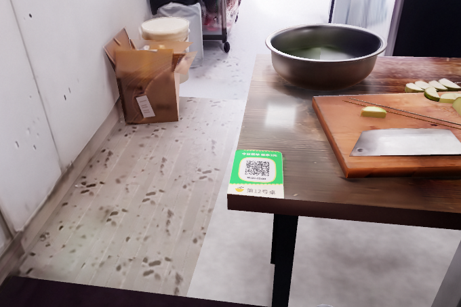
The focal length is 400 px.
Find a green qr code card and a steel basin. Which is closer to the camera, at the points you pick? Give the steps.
Green qr code card: at (255, 170), depth ≈ 65.7 cm
Steel basin: at (348, 60), depth ≈ 81.1 cm
Comparison: 65.7 < 81.1
Closer: green qr code card
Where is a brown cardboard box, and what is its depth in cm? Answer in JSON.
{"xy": [157, 64], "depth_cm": 211.5}
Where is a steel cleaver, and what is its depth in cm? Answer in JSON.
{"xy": [422, 144], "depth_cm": 65.2}
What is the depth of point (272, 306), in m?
1.004
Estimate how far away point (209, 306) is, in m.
1.285
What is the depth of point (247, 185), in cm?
62.6
